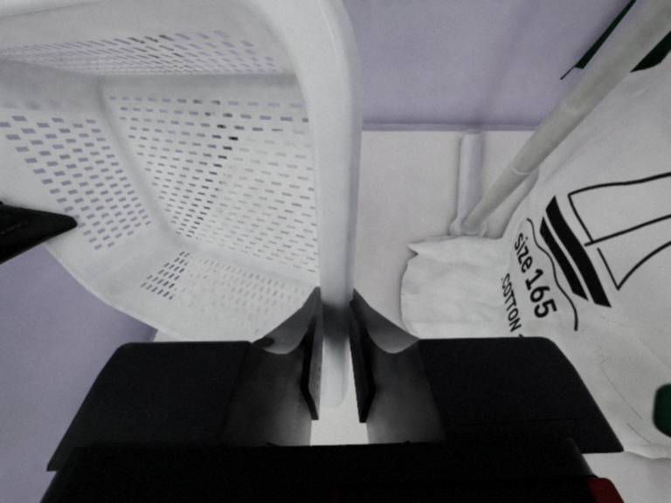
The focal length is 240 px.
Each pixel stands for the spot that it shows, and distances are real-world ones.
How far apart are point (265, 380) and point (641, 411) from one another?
0.45 metres

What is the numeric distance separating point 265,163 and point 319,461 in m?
0.22

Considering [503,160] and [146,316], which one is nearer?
[146,316]

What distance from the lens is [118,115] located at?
0.829 ft

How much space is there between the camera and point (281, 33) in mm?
61

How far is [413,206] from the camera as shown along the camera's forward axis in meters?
0.45

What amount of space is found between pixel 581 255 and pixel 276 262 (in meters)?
0.36

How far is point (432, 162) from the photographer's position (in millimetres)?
466

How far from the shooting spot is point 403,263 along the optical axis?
16.72 inches

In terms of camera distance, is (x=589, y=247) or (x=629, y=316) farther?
(x=589, y=247)

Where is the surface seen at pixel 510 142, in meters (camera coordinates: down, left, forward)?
(-0.198, -0.319, 0.434)

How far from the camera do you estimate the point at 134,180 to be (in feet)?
0.97

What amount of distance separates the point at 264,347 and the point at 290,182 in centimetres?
17.3

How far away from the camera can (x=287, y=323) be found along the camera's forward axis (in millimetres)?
90

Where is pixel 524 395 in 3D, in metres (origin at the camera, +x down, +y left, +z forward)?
(0.018, -0.024, 0.030)

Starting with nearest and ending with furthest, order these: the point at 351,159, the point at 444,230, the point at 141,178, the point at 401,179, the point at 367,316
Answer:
the point at 351,159
the point at 367,316
the point at 141,178
the point at 444,230
the point at 401,179

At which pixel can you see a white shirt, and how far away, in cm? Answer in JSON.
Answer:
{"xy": [666, 451], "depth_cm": 26.6}

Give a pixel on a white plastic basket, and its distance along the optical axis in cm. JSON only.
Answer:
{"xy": [335, 92], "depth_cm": 6.3}

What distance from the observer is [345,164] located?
0.243 feet

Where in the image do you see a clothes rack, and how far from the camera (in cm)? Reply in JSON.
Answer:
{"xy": [616, 53], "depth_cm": 13.1}
